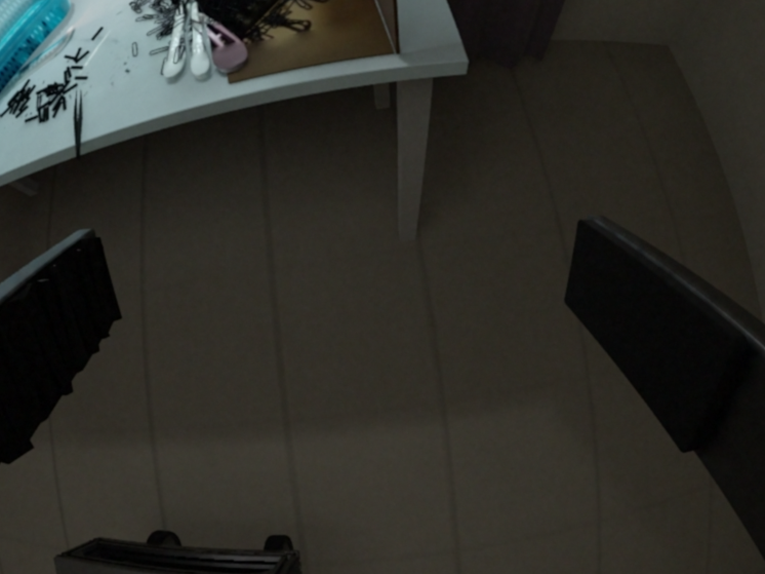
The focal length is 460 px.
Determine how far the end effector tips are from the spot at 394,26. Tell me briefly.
About 42.4 centimeters straight-line.
